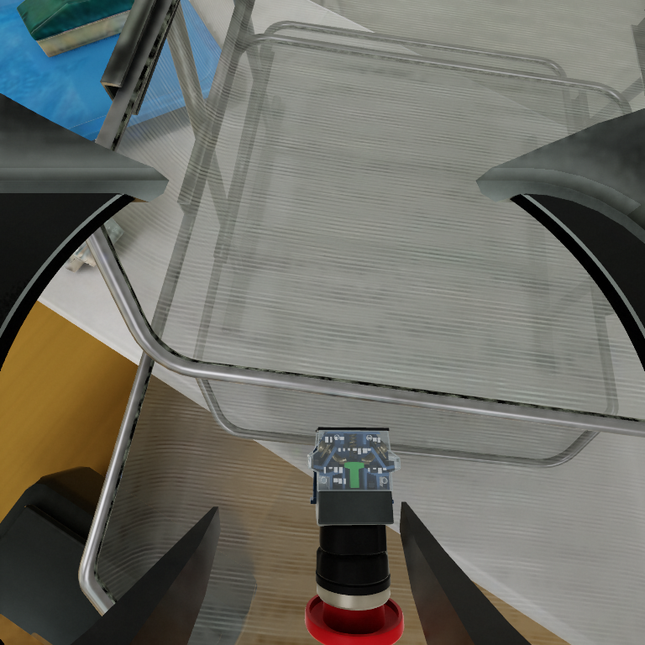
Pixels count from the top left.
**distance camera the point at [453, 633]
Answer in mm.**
About 65 mm.

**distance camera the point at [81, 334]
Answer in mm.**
About 952 mm.

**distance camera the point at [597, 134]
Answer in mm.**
About 12 mm.

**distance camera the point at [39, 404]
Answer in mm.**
About 892 mm.

